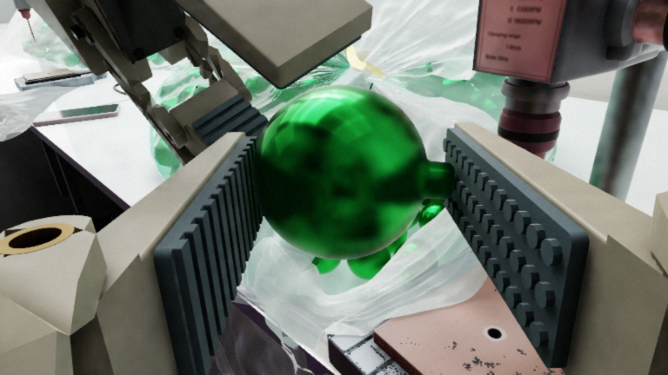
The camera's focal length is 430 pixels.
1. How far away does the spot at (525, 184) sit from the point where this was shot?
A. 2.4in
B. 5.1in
A. 2.4in
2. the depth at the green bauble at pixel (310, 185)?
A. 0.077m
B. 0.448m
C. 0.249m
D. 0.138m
A. 0.077m
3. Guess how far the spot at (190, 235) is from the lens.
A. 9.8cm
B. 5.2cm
B. 5.2cm
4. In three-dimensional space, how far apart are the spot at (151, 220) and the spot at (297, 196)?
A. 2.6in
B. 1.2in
B. 1.2in
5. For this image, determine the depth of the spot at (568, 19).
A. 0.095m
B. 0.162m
B. 0.162m
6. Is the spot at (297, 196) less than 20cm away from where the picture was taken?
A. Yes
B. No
A. Yes
